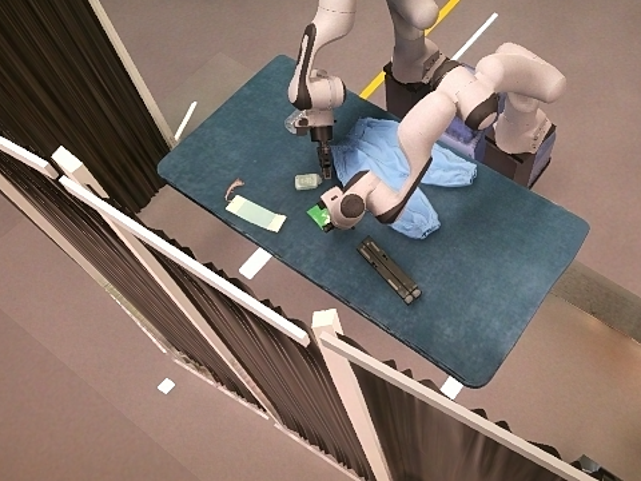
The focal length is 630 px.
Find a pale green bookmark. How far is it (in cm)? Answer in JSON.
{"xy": [247, 209], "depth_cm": 214.9}
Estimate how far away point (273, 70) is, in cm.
245.7
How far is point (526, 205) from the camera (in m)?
2.16
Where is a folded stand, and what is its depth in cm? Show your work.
Position in the image: (405, 283)
Opposite edges: (362, 240), (416, 299)
Size in pixels = sqrt((416 - 362)**2 + (299 - 240)**2) = 80 px
Real size ~ 27.2 cm
Distance from the camera = focal length * real size / size in pixels = 630 * 27.2 / 80 = 214.2 cm
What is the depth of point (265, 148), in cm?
227.4
